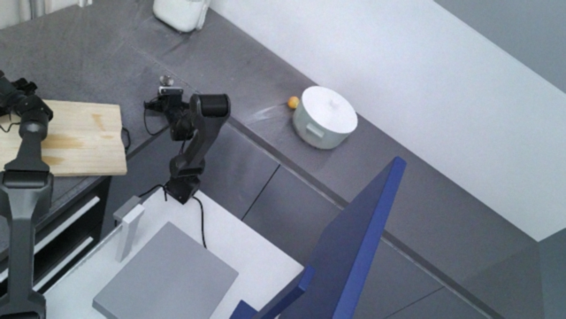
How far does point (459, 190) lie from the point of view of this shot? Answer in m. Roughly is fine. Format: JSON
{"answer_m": 1.9}
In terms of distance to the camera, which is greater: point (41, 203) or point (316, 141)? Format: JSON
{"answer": "point (316, 141)"}
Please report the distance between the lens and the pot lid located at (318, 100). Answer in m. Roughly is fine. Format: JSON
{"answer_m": 1.6}
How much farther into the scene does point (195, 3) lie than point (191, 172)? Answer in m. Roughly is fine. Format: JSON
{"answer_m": 0.4}
